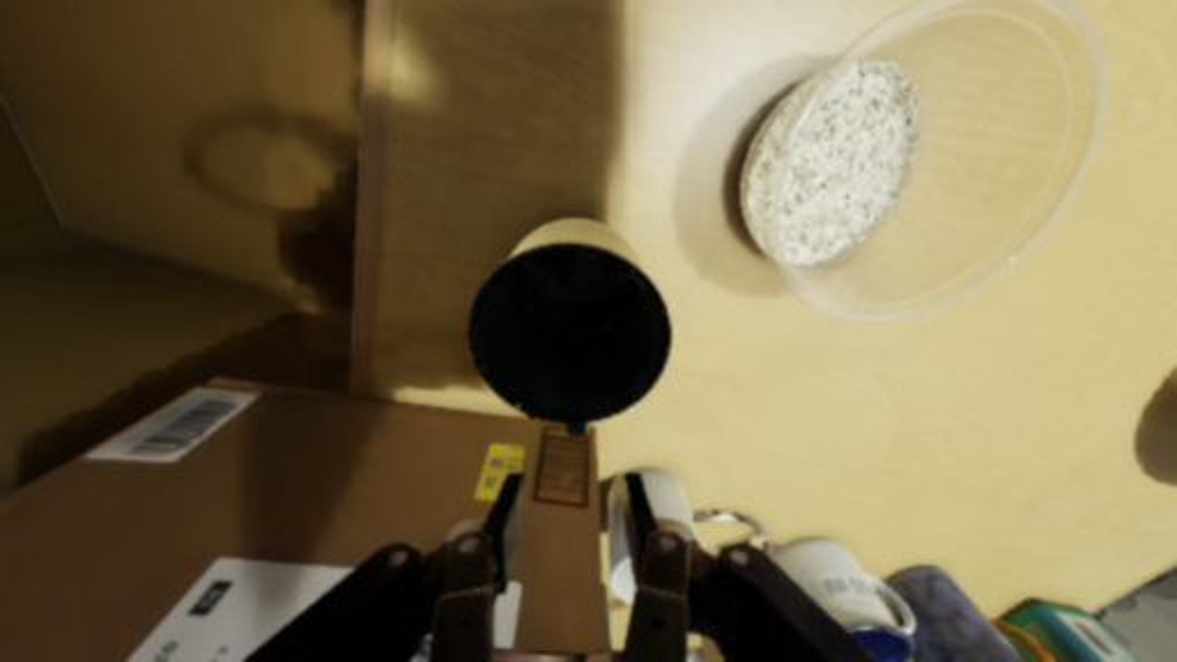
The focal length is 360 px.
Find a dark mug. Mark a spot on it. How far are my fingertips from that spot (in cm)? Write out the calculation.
Where the fingertips would meet: at (574, 493), depth ≈ 15.2 cm
Dark mug: at (589, 359), depth ≈ 25.1 cm
Forward = object depth − fingertip depth = 25.1 − 15.2 = 9.9 cm
Right of the fingertips ≈ 0.7 cm
Down from the fingertips ≈ -4.8 cm
Distance = √(forward² + right² + down²) = √(9.9² + 0.7² + (-4.8)²) = 11.0 cm
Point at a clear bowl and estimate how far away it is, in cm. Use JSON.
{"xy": [1021, 86], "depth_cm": 16.3}
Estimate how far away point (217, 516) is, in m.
0.20
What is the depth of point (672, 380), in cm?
30.1
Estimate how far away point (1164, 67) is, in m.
0.20
